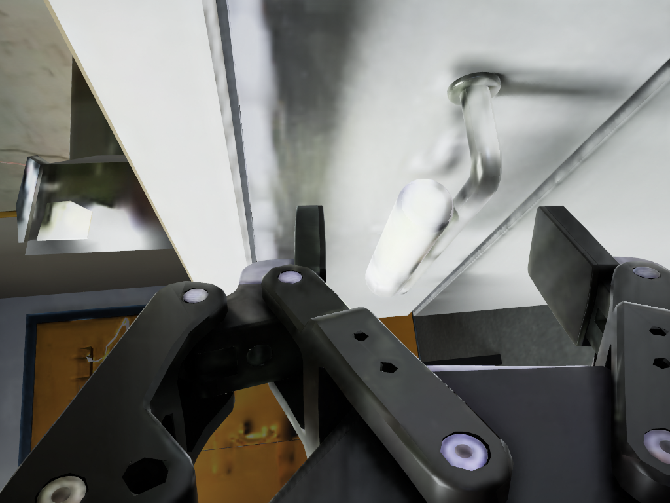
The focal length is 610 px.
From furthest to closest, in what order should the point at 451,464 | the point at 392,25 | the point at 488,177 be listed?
the point at 488,177, the point at 392,25, the point at 451,464

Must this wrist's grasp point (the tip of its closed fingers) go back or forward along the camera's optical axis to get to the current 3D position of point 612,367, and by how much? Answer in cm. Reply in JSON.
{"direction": "back", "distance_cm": 7.6}

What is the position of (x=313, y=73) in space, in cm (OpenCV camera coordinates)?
(-0.6, -4.9, 16.8)

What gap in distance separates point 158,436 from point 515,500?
47 millimetres

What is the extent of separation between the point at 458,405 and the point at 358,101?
124mm

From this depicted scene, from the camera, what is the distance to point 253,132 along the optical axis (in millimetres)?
197

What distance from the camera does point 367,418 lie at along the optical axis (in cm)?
8.4

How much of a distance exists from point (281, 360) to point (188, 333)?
0.024 meters

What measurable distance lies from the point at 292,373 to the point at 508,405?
49 mm

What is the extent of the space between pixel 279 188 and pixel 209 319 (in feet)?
0.446

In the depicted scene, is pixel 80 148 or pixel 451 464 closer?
pixel 451 464

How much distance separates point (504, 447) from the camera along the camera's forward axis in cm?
7.4

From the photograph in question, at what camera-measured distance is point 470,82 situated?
0.178 m

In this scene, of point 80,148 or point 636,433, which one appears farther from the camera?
point 80,148

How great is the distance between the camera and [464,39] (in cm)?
16.1

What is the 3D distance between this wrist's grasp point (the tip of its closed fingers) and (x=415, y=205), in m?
0.024

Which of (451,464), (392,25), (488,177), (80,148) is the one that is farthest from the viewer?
(80,148)

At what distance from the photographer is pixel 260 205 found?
257 mm

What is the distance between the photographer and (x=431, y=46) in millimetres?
162

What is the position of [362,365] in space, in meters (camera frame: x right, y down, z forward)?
(0.004, 0.017, 0.088)

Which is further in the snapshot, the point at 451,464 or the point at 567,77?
the point at 567,77

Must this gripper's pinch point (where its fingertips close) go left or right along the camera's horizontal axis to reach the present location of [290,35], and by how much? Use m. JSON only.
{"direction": "left", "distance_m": 0.037}

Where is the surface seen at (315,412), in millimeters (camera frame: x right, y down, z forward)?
(-3, 27, 104)

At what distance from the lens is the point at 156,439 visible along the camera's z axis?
0.081 m

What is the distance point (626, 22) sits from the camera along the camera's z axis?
16.1 cm

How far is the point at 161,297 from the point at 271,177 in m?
0.123

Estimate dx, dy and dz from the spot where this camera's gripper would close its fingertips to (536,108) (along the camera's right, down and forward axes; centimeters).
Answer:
(4.1, -4.2, 2.9)
